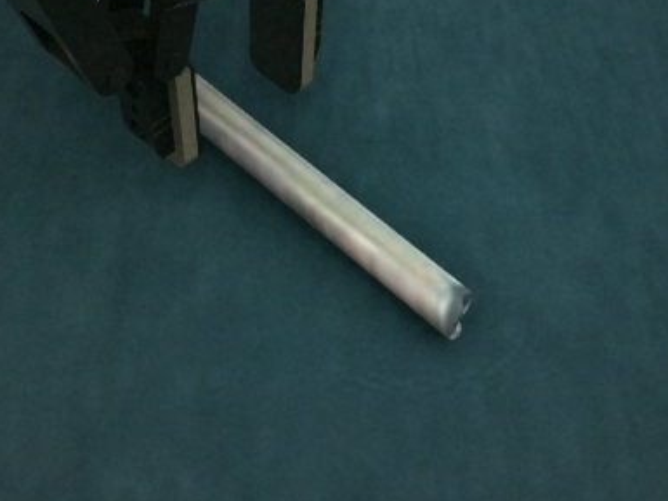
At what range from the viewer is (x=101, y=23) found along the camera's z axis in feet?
0.78

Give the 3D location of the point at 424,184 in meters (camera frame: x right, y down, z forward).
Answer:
(0.029, -0.021, 0.329)

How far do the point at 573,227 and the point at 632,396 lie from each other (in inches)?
2.33

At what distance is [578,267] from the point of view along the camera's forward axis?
0.31 m

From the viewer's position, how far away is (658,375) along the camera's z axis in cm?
29.1

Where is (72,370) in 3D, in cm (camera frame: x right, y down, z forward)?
(-7.2, 3.3, 28.4)

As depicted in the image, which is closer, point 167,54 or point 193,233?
point 167,54

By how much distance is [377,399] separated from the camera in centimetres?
28.2

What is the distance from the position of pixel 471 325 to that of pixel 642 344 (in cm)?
4.9

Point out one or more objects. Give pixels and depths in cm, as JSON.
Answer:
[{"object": "whitish tube", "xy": [314, 200], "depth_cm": 30.7}]

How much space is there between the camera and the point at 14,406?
277mm

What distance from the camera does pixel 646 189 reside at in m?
0.33

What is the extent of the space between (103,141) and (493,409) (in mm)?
152

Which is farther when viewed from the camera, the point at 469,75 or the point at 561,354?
the point at 469,75

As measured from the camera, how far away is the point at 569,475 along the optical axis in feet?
0.89

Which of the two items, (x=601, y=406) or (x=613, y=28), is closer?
(x=601, y=406)

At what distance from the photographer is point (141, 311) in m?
0.30

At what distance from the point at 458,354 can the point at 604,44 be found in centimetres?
14.7
